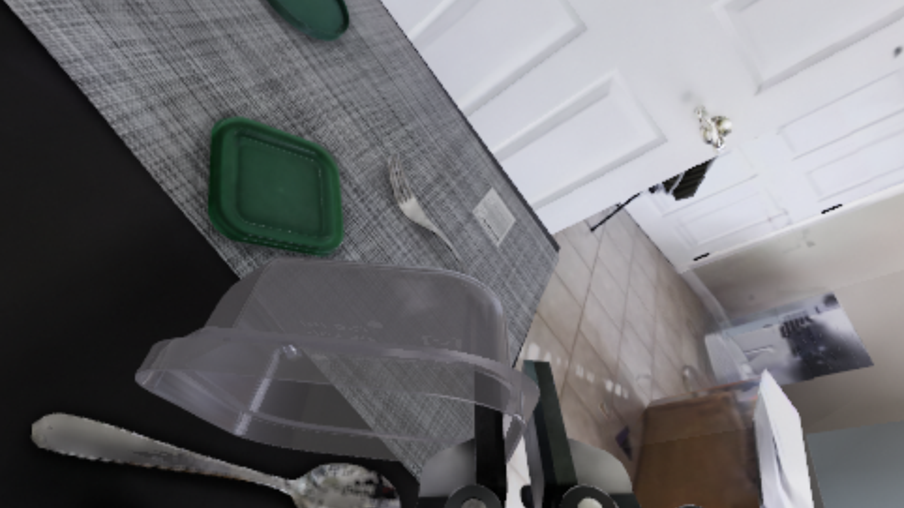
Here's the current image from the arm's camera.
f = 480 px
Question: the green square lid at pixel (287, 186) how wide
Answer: 86 millimetres

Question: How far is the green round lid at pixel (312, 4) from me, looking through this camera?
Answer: 419 millimetres

